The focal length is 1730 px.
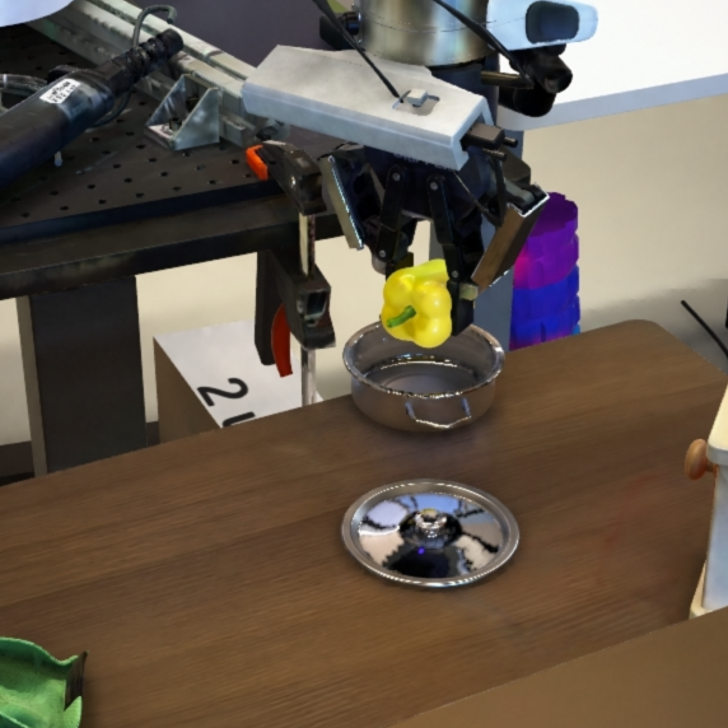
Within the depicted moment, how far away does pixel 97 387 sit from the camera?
1211 millimetres

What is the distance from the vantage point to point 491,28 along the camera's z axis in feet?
3.017

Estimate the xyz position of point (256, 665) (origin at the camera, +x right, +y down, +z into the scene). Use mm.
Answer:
(-54, 150, 863)

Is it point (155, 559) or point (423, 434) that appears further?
point (423, 434)

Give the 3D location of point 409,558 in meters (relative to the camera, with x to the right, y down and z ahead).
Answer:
(0.024, 0.105, 0.935)

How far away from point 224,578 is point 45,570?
0.318 feet

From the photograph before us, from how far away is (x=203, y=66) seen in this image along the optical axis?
1.218 meters

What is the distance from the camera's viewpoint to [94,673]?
856mm

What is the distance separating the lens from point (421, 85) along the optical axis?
886mm

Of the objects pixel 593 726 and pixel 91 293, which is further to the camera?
pixel 91 293

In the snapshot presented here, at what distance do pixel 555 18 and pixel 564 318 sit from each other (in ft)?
3.400

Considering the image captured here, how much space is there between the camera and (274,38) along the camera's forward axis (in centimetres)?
141.7

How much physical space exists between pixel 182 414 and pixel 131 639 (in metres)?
1.232

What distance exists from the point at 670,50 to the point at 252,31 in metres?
0.382

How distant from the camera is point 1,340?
2.510 meters

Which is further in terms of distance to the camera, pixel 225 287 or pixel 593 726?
pixel 225 287

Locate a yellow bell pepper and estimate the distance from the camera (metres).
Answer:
[427, 301], 1.016 metres

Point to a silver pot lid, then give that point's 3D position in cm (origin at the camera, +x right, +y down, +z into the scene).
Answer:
(400, 537), at (2.0, 9.5, 94.8)

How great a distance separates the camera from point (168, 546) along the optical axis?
0.946 m
